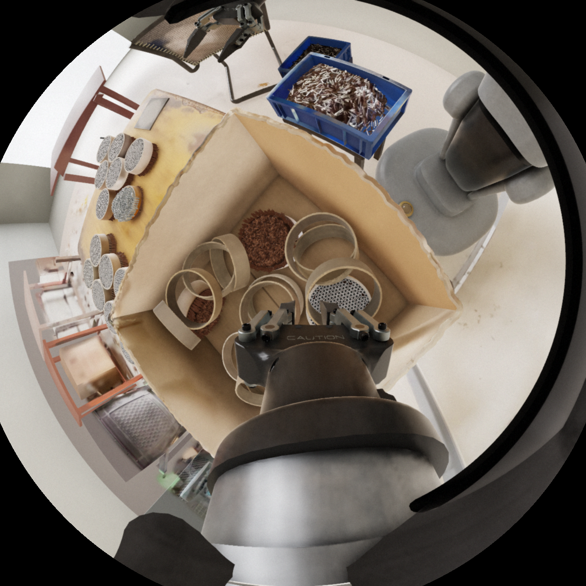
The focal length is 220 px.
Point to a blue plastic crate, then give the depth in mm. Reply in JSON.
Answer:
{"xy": [312, 123], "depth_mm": 576}

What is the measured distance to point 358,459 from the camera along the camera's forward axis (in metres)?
0.031

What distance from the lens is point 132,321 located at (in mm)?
291

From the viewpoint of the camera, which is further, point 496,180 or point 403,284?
point 496,180

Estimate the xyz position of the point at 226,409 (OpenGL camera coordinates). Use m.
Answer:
(-0.112, -0.198, -0.327)

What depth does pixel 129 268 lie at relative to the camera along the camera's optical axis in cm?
22.6

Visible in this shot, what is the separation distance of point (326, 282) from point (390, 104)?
75.1cm

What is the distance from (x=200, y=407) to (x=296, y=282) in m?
0.253

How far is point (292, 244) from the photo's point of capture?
0.945 feet

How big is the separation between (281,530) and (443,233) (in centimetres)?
95.1

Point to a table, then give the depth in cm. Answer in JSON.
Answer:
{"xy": [123, 111], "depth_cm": 72.3}

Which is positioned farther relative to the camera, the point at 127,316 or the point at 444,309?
the point at 127,316

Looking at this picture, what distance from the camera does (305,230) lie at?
33.6cm

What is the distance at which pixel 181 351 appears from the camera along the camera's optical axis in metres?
0.341

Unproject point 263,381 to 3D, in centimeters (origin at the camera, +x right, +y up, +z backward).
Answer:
(-1.5, -4.5, -10.6)

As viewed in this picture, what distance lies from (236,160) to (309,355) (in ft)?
0.833

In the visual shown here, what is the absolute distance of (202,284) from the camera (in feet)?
1.143

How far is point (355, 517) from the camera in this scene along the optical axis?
1.9cm

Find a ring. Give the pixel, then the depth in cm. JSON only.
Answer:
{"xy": [317, 274], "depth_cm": 23.3}

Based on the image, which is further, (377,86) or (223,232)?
(377,86)
